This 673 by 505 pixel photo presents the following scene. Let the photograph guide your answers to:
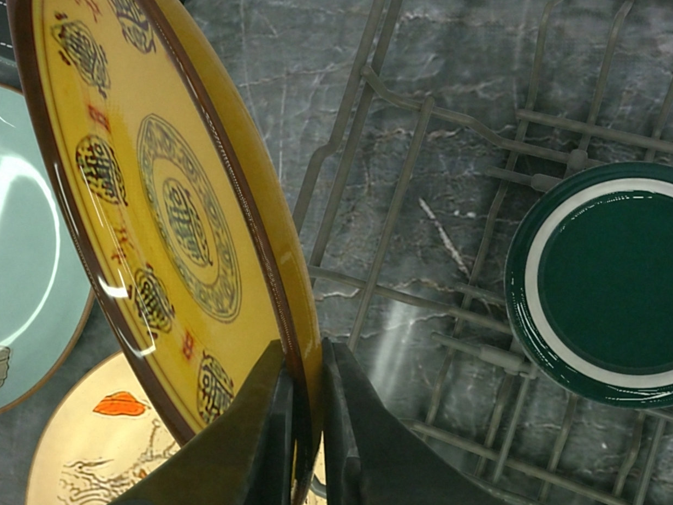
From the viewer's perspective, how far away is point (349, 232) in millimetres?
372

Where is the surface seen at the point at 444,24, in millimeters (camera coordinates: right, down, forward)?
(55, -115, 367)

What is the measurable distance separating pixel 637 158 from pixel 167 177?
23.7 cm

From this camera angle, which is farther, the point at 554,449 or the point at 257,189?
the point at 554,449

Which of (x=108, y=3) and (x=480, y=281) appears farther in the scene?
(x=480, y=281)

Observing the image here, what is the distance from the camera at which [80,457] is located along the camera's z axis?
0.390m

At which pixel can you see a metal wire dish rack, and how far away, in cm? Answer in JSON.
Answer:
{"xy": [489, 352], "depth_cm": 33.0}

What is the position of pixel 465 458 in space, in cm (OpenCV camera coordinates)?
(6.2, 9.9, 34.5)

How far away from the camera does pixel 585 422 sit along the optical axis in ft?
1.085

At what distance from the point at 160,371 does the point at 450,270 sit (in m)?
0.170

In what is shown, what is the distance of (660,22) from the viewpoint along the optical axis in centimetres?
33.6

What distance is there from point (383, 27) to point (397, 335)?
0.147 meters

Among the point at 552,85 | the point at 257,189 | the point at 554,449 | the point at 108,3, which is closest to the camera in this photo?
the point at 257,189

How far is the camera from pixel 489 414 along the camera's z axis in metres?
0.344

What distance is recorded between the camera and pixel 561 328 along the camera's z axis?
243mm

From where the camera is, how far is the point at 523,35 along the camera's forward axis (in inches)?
13.96

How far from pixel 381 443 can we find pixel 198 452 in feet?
0.077

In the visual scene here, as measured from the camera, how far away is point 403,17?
0.374 m
